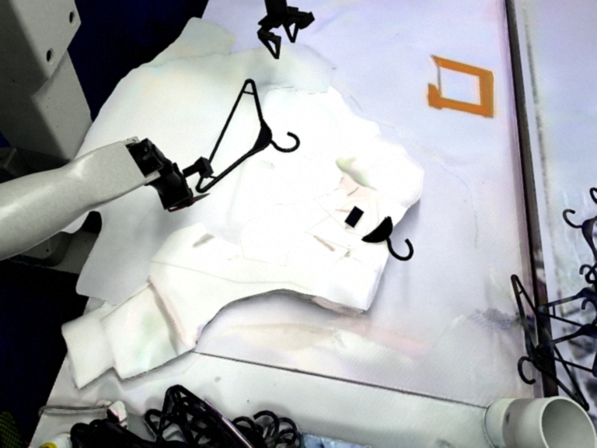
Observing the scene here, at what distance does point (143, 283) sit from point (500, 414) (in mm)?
991

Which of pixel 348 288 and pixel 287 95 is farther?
pixel 287 95

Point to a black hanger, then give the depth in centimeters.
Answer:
(263, 140), 115.1 centimeters

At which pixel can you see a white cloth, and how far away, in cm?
(343, 243), 108.2 cm

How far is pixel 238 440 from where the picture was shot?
0.937 metres

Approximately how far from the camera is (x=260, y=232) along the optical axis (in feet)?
3.560

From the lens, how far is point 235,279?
3.428 ft

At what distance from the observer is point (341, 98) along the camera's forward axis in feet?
4.701

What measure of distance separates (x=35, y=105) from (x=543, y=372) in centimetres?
149.9

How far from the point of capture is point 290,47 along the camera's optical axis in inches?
58.69

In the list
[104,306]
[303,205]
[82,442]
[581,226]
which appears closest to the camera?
[82,442]

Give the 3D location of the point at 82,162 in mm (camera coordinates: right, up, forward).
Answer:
(-367, 105, 677)

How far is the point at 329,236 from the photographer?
1.098 metres

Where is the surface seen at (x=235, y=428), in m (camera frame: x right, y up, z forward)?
(-0.148, -0.478, 0.932)

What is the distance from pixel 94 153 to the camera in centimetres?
69.4

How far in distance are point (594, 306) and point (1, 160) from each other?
79.77 inches

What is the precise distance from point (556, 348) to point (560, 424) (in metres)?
0.257

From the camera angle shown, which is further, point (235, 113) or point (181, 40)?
point (181, 40)

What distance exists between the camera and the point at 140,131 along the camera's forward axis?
1.168 m

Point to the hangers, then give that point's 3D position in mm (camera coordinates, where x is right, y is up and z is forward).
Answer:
[533,355], at (672, -374, 1141)
